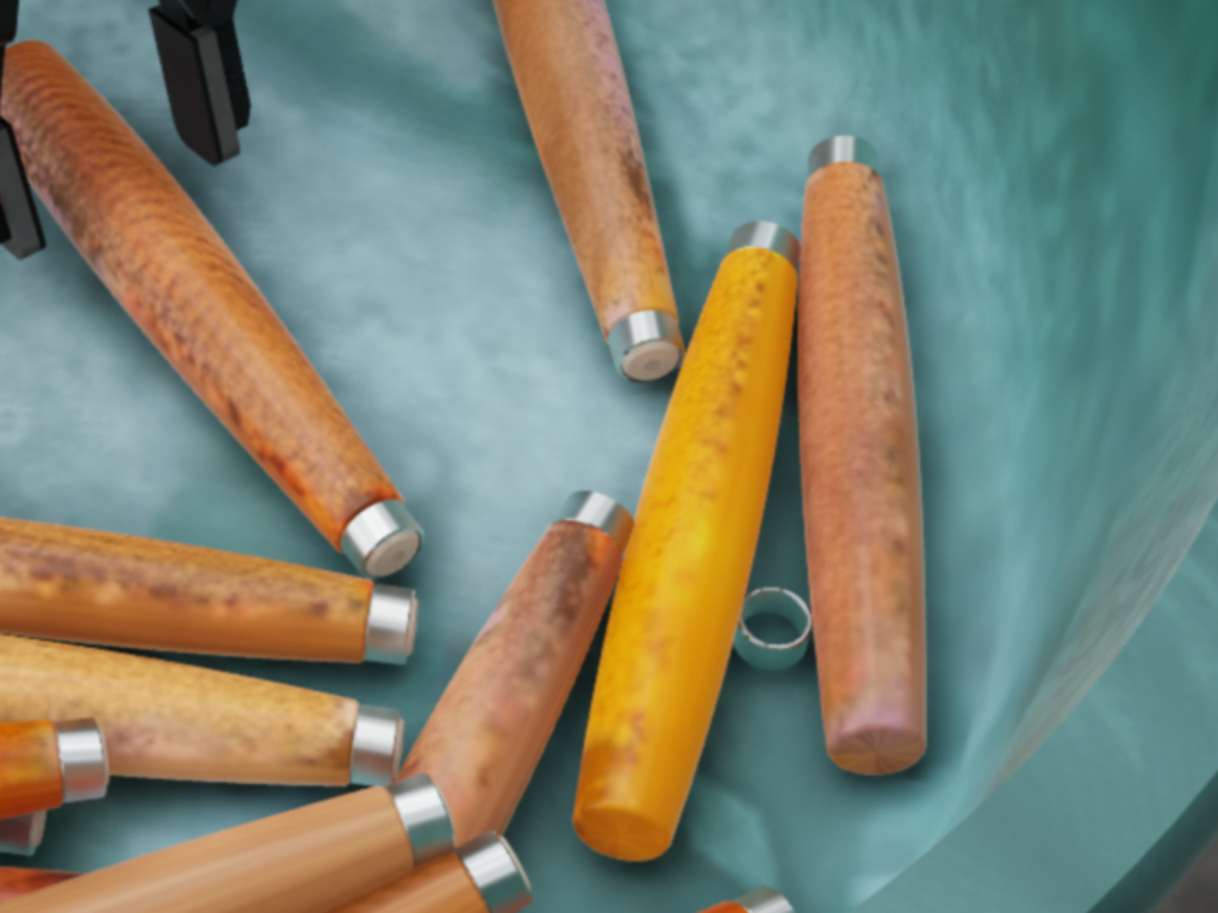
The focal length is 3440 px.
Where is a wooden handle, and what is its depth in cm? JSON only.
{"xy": [107, 181], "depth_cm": 83.8}
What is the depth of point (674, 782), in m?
0.748
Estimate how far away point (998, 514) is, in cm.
81.4
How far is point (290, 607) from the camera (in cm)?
77.2
